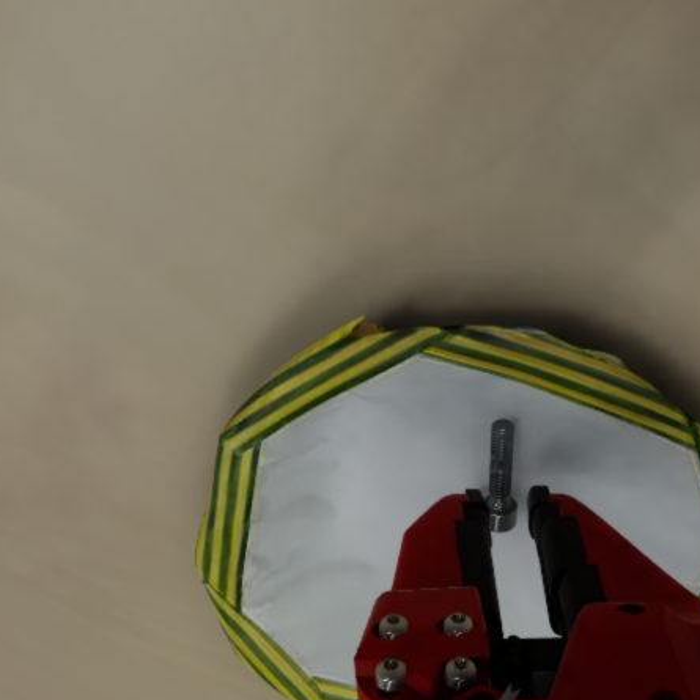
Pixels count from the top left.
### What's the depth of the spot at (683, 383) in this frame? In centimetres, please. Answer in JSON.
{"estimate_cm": 20.3}

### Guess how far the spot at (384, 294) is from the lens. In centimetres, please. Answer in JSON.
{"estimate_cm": 20.8}

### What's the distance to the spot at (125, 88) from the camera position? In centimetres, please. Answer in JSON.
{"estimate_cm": 19.8}

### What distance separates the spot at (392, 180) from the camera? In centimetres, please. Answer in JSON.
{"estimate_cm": 19.5}

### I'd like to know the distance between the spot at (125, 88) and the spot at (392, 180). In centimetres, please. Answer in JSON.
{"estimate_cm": 6.6}

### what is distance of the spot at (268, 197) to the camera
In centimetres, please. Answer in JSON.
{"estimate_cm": 20.3}

